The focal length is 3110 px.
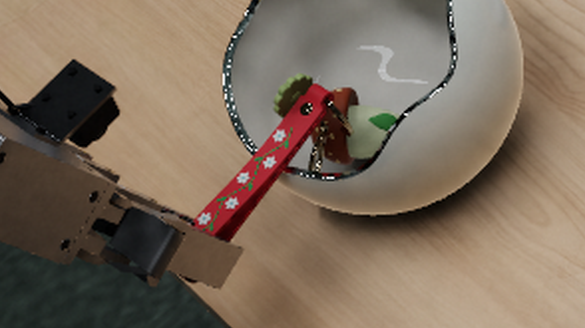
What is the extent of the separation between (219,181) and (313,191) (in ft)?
0.353

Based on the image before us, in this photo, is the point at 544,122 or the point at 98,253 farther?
the point at 544,122

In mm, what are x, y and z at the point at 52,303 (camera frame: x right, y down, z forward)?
(-190, 110, 2464)

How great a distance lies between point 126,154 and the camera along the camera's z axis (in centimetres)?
156.7

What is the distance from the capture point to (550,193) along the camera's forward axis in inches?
56.27

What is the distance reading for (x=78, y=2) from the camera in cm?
166.1

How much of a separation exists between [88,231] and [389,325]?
180 mm

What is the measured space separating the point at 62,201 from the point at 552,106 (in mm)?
296

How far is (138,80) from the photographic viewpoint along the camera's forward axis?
5.249 feet

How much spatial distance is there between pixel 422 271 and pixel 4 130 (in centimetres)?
26.4

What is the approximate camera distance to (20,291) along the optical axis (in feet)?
8.163

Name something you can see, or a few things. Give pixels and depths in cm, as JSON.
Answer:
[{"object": "keychain", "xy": [361, 132], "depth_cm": 145.7}]

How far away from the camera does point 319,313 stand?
4.726 feet

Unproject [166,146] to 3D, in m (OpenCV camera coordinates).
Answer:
(-0.063, -0.009, 1.559)

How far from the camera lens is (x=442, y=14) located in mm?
1493

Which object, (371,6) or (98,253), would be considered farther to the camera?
(371,6)

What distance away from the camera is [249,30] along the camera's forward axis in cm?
147.9
